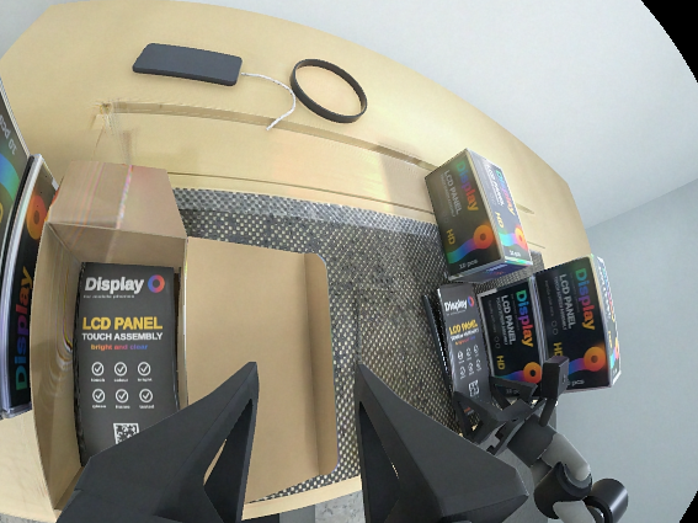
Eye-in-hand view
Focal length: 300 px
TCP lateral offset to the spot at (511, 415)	0.234m to the right.
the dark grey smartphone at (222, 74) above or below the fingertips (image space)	Above.
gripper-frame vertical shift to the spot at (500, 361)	0.197m down.
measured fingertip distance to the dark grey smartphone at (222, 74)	0.419m.
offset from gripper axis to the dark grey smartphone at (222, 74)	0.126m to the left, 0.207m up.
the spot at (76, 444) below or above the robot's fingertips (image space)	Below.
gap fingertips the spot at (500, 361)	0.422m.
